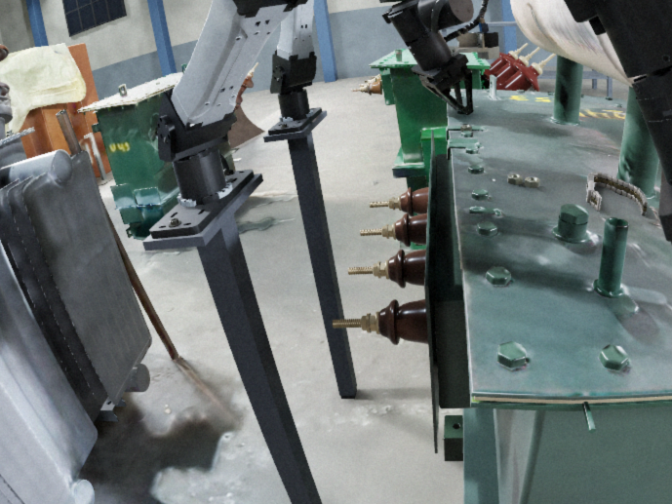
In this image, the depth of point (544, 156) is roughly 56.0cm.
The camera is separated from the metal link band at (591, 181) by 43.6cm.
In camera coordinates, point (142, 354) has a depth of 139.5cm.
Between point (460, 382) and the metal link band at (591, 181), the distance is 25.2cm.
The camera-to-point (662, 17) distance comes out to 15.5cm.
